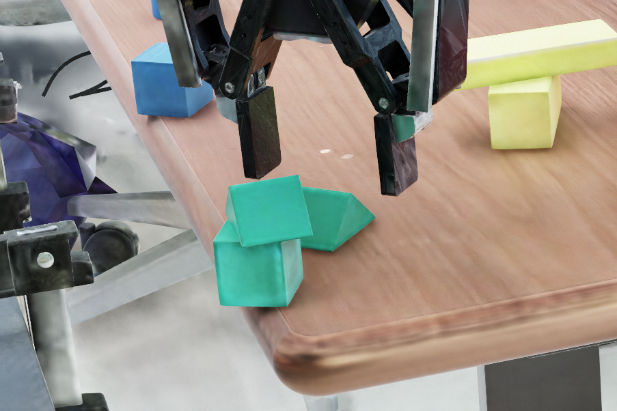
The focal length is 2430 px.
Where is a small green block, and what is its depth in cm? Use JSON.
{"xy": [282, 205], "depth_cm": 98.8}
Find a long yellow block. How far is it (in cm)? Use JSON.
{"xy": [497, 63], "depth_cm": 112.9}
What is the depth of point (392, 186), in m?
1.030
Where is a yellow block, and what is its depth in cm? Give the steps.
Position in the image: (510, 125)
Opposite edges: (523, 80), (528, 148)
Size in pixels = √((528 - 523)² + (148 - 80)²) = 68 px
Real size ≈ 3.2 cm
Distance from the camera = focal length × real size / size in pixels = 2430 × 3.2 / 68 = 114.4 cm
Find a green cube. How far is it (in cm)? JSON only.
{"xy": [276, 277], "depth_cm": 98.9}
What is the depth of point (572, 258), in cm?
101.4
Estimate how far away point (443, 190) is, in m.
1.096
